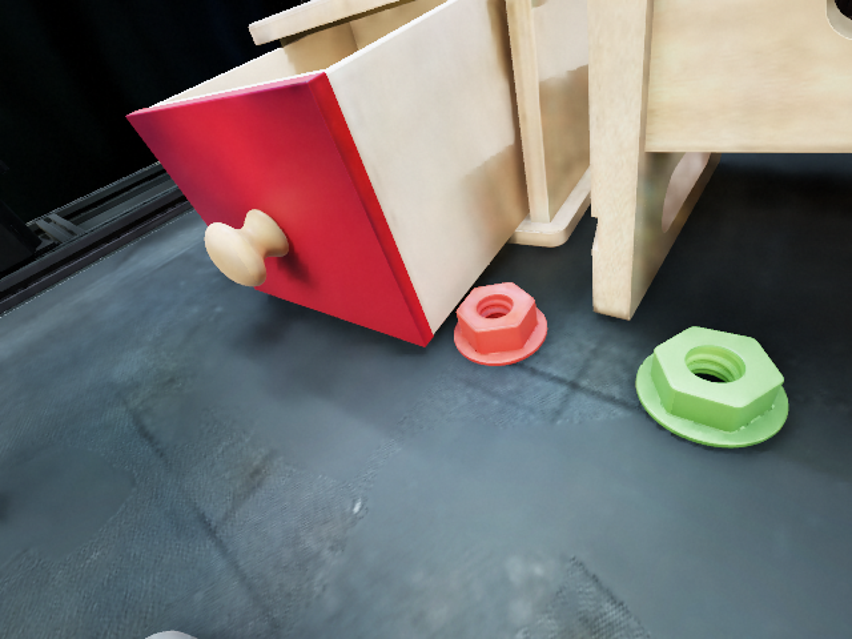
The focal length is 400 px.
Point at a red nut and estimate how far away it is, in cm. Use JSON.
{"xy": [513, 332], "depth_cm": 13.2}
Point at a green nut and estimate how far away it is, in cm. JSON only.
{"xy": [758, 378], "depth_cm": 9.7}
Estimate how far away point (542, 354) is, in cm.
13.7
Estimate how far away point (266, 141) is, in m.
0.112
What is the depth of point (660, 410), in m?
0.108
